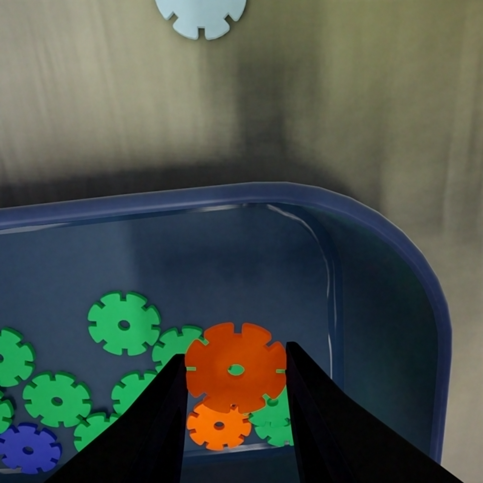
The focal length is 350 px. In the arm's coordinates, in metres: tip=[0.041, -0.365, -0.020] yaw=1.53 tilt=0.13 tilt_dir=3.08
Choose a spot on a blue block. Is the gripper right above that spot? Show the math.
Blue block: pixel (13, 444)
Going straight down, the gripper lands at: (235, 291)
Error right in the image ≈ -0.118 m
Error up in the image ≈ -0.081 m
Image right, in the arm's axes = (cos(yaw), sin(yaw)) = (cos(1.53), sin(1.53)) = (0.041, 0.999)
Image up, in the arm's axes = (-sin(yaw), cos(yaw)) = (-0.999, 0.041)
Move = error right * image right + error up * image up = -0.118 * (0.041, 0.999) + (-0.081) * (-0.999, 0.041) = (0.076, -0.121) m
Target = tip + move = (0.041, -0.365) + (0.076, -0.121) = (0.117, -0.486) m
Distance to move = sqrt(0.076^2 + (-0.121)^2) = 0.143 m
Lined up (within 0.02 m)? 0.143 >= 0.02, so no
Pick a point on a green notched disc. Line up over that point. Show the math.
Green notched disc: pixel (110, 333)
Going straight down, the gripper lands at: (235, 291)
Error right in the image ≈ -0.058 m
Error up in the image ≈ -0.017 m
Image right, in the arm's axes = (cos(yaw), sin(yaw)) = (cos(1.53), sin(1.53)) = (0.041, 0.999)
Image up, in the arm's axes = (-sin(yaw), cos(yaw)) = (-0.999, 0.041)
Move = error right * image right + error up * image up = -0.058 * (0.041, 0.999) + (-0.017) * (-0.999, 0.041) = (0.015, -0.059) m
Target = tip + move = (0.041, -0.365) + (0.015, -0.059) = (0.056, -0.424) m
Distance to move = sqrt(0.015^2 + (-0.059)^2) = 0.061 m
Lined up to begin with (within 0.02 m)? 0.061 >= 0.02, so no
